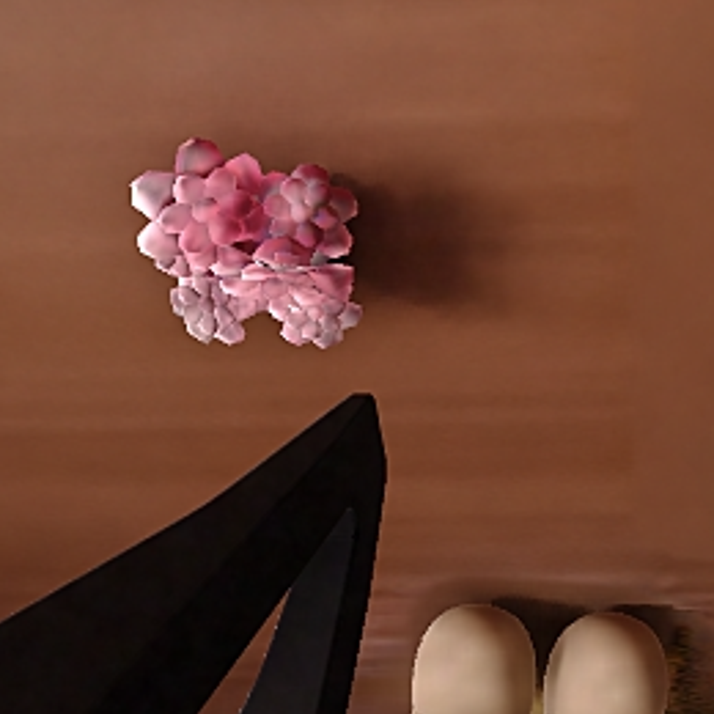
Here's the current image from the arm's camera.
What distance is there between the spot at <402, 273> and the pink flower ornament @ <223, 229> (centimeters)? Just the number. 4.8
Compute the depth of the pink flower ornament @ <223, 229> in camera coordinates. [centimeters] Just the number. 18.2
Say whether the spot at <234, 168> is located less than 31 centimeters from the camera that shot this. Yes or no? yes
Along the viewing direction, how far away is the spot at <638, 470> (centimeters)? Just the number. 24.6
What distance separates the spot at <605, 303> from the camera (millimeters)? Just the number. 209
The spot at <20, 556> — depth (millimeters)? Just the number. 312
